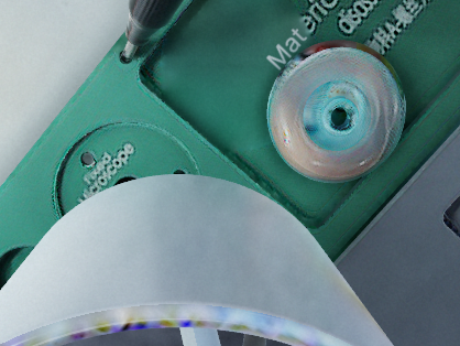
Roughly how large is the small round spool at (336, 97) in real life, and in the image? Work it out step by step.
True span ≈ 4.3 cm
Endpoints: (336, 39), (336, 182)
Apparent span = 182 - 39 = 143 px
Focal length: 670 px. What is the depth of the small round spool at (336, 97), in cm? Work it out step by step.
Distance = focal length * true span / apparent span = 670 * 4.3 / 143 = 20.1 cm
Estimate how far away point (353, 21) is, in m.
0.21
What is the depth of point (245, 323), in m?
0.07
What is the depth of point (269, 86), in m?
0.21
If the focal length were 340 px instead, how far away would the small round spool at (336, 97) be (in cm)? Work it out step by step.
Distance = focal length * true span / apparent span = 340 * 4.3 / 143 = 10.2 cm
